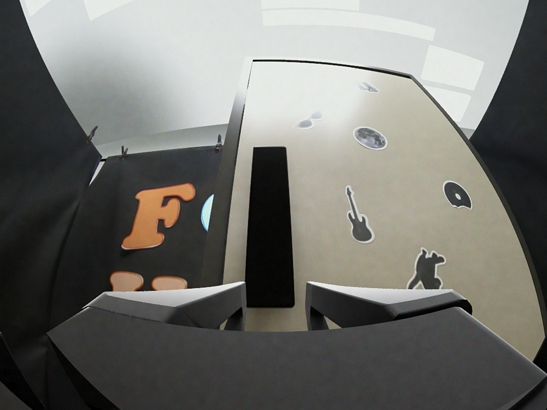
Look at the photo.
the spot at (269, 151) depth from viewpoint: 20.6 cm
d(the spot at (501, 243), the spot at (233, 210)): 31.5 cm
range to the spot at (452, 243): 19.1 cm
